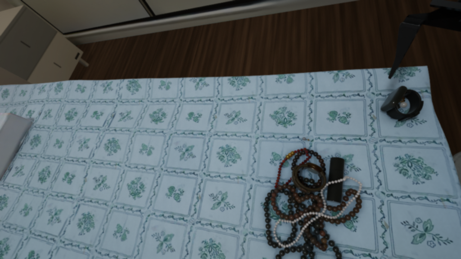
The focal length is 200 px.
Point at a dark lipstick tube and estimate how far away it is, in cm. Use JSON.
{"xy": [336, 189], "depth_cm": 31.4}
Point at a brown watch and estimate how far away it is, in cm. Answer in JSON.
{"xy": [296, 183], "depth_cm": 32.8}
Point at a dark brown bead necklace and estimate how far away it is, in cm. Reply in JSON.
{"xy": [303, 248], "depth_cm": 29.9}
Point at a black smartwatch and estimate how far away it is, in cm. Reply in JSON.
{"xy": [416, 100], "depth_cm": 33.3}
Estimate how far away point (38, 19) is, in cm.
123.8
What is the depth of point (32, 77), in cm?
121.4
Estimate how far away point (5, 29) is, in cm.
110.1
